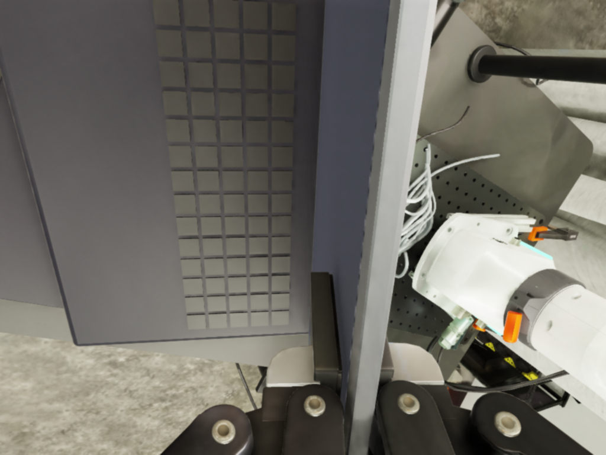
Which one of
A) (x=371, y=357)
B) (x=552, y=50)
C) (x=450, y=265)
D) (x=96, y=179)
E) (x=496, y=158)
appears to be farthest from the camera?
(x=552, y=50)

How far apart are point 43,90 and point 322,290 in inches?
10.15

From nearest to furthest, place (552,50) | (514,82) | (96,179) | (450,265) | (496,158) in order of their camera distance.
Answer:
(96,179)
(450,265)
(514,82)
(496,158)
(552,50)

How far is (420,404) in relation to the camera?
0.267 ft

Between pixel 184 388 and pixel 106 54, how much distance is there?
72.03 inches

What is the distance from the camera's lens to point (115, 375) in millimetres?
1635

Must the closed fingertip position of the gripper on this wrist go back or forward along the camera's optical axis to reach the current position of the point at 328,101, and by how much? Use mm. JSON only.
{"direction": "forward", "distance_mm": 58}

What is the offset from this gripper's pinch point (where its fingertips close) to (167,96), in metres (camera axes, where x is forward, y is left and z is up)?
(0.143, 0.107, 0.114)

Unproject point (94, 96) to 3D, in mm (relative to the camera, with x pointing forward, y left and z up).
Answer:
(263, 143, 90)

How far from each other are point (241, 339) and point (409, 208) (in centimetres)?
32.8

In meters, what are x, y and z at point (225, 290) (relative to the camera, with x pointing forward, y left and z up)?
(0.339, 0.069, -0.056)

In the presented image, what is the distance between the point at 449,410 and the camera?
8.4 cm

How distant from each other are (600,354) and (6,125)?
2.134ft

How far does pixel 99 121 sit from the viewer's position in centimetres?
27.0

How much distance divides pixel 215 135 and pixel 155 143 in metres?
0.044

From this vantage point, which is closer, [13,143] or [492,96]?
[13,143]

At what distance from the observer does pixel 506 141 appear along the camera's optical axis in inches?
25.53

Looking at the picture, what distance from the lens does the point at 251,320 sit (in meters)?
0.354

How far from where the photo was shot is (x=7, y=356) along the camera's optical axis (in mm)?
1430

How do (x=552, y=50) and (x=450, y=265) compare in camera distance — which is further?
(x=552, y=50)

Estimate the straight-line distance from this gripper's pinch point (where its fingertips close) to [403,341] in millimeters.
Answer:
678

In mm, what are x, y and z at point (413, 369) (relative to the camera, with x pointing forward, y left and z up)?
(93, -27, -34)

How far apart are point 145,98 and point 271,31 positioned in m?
0.098

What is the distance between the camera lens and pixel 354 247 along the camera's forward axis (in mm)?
83

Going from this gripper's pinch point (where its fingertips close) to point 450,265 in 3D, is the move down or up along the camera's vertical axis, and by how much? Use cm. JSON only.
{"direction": "down", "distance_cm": 3.3}

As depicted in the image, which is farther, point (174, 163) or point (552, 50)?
point (552, 50)

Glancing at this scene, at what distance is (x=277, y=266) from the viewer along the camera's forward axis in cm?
33.4
